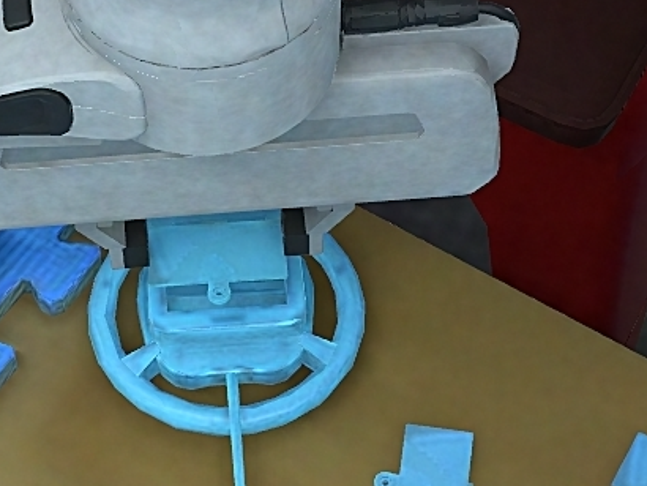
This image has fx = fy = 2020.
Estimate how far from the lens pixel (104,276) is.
80.2 cm

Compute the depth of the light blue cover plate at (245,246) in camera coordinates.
76.5 cm

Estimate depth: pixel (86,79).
61.5 cm

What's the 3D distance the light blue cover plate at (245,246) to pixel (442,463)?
11.1 cm

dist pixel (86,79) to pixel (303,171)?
10.9 cm

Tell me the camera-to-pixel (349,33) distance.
66.0 cm

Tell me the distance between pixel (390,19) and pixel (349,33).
1.4 cm

